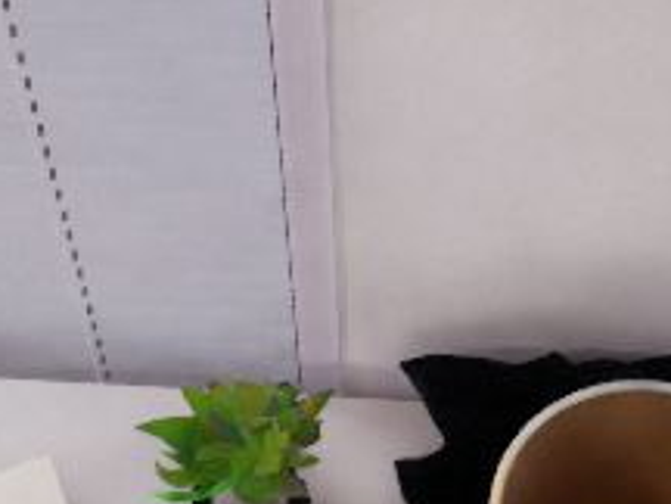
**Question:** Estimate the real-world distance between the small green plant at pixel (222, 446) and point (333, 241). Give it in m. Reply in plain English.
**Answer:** 0.151 m

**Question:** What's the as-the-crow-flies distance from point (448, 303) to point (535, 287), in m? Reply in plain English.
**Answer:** Around 0.060 m.

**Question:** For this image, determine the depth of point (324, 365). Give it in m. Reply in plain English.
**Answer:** It's roughly 1.218 m from the lens.

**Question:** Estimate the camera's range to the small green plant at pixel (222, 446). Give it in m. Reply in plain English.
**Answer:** 1.110 m or so.

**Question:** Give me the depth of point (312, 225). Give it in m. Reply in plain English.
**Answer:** About 1.073 m.

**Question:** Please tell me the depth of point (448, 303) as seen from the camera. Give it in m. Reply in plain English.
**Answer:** Roughly 1.148 m from the viewpoint.

